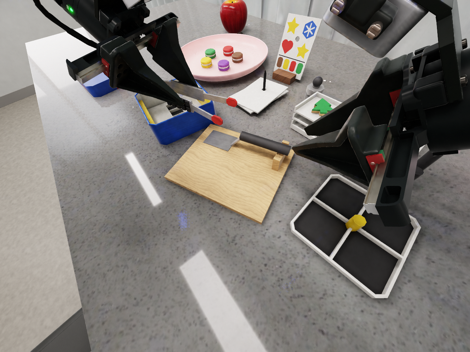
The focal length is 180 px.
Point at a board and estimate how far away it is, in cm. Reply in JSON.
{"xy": [254, 167], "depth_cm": 27.3}
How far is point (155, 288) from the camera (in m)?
0.200
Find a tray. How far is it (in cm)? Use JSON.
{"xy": [367, 266], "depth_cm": 19.5}
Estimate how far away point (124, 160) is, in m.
0.311
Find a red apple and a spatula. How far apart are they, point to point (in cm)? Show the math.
Red apple: at (234, 9), depth ≈ 53.1 cm
Spatula: at (229, 140), depth ≈ 30.8 cm
Difference across the image ≈ 42.8 cm
Depth difference = 53.1 − 30.8 = 22.3 cm
Straight-line distance = √(difference across the image² + depth difference²) = √(42.8² + 22.3²) = 48.3 cm
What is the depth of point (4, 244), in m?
1.081
